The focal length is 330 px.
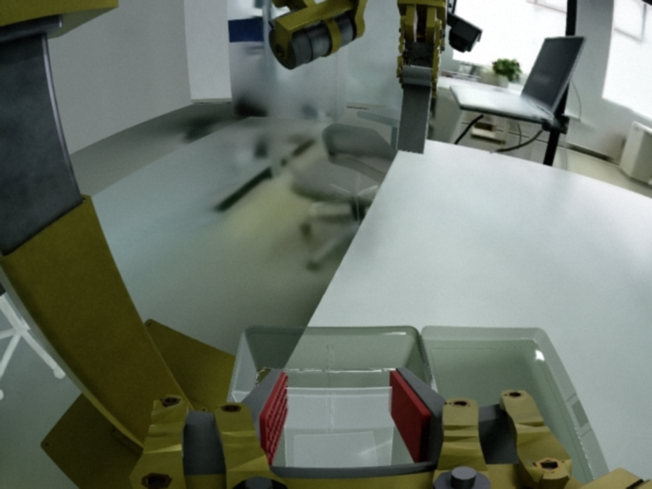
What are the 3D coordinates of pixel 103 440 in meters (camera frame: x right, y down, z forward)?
(-0.501, 0.440, 0.521)

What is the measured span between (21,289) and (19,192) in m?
0.103

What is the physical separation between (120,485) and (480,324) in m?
0.722

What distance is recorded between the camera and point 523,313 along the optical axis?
0.277m

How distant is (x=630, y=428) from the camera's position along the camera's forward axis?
0.155 meters

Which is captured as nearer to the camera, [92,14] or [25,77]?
[25,77]

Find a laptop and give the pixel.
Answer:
[545, 81]

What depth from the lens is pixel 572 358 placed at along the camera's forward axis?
226 mm

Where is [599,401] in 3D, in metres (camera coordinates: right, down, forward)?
(0.231, 0.133, 0.184)

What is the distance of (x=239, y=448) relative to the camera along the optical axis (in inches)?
2.45

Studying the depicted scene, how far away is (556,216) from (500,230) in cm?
15.1

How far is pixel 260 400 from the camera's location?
10.4cm

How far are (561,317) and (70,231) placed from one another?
54.0 cm

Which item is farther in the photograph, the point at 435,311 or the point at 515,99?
the point at 515,99

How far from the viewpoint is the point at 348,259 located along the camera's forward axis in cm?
35.0

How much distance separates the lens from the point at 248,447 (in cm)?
6.3

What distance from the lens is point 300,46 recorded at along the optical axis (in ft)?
1.357

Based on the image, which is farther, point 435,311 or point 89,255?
point 89,255
